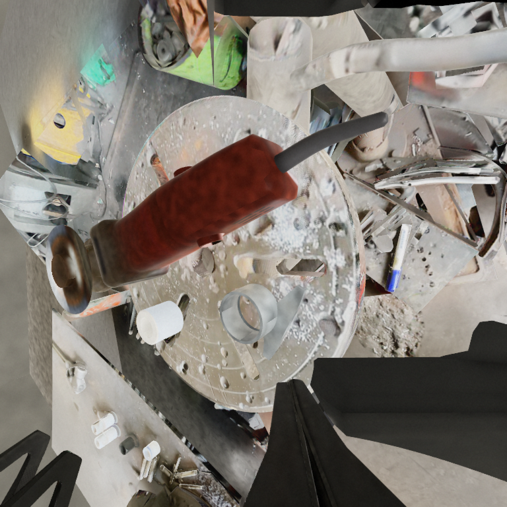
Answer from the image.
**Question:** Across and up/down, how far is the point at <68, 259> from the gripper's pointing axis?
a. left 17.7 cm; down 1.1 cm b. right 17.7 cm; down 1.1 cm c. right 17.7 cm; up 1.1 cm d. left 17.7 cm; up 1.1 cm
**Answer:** a

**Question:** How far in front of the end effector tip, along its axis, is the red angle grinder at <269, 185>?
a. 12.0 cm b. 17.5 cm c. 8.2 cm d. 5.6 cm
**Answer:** c

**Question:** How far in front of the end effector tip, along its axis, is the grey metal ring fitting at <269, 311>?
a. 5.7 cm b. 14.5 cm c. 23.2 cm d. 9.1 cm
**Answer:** d

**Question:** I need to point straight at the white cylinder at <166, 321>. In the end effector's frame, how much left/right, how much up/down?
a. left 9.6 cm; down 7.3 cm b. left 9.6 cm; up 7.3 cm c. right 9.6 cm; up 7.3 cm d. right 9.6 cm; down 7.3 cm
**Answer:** a

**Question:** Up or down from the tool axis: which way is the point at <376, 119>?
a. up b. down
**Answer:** a

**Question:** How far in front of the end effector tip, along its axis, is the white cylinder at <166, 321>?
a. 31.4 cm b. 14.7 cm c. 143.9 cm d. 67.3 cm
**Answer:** b

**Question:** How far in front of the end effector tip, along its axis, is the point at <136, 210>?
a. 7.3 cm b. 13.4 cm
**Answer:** b

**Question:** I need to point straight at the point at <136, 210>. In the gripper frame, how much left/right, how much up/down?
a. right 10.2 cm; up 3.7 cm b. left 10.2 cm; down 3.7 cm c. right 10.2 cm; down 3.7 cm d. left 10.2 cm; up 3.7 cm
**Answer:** d

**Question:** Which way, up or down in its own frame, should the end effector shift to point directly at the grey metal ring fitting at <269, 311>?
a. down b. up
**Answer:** a

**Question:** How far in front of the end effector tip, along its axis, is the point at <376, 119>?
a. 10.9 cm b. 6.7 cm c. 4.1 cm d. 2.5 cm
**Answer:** b

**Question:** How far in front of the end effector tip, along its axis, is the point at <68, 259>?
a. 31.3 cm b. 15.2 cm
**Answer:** b

